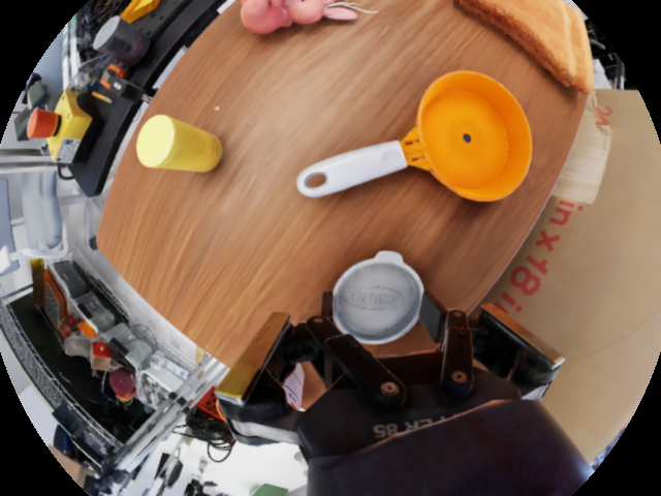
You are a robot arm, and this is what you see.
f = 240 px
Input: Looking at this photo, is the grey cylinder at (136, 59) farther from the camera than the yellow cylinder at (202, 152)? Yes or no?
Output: Yes
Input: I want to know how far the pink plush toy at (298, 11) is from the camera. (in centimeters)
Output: 11
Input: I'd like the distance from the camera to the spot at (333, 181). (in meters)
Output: 0.13
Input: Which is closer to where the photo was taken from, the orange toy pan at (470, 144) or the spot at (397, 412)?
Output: spot at (397, 412)
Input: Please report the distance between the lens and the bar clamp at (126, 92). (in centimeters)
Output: 14
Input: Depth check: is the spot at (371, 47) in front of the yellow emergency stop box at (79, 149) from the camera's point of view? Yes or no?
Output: Yes
